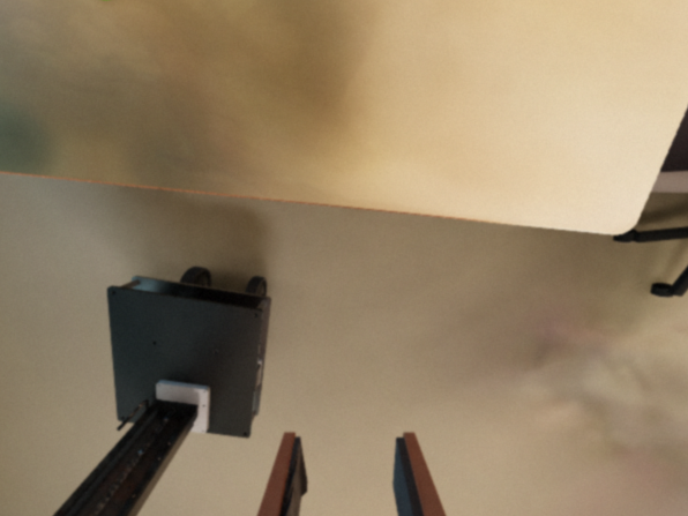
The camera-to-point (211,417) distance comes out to 0.9 m.
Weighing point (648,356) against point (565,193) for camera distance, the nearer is point (565,193).
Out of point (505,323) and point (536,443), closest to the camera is point (505,323).
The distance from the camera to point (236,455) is 1.4 m.
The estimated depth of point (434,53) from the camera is 0.3 m.
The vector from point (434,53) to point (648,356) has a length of 1.9 m.
